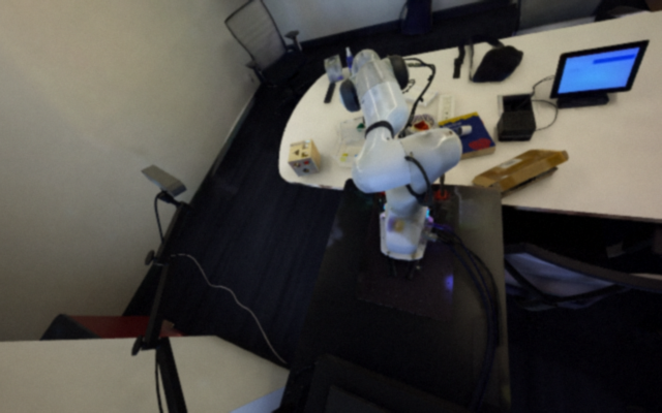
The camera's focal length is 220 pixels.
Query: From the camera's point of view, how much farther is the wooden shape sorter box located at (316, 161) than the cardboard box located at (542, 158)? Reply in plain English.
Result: Estimated 42.9 cm.
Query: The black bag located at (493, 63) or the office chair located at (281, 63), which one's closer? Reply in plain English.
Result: The black bag, it seems.
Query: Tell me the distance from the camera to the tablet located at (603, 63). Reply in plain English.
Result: Estimated at 91.9 cm.
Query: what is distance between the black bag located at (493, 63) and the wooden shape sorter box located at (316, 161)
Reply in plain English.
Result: About 112.1 cm apart.
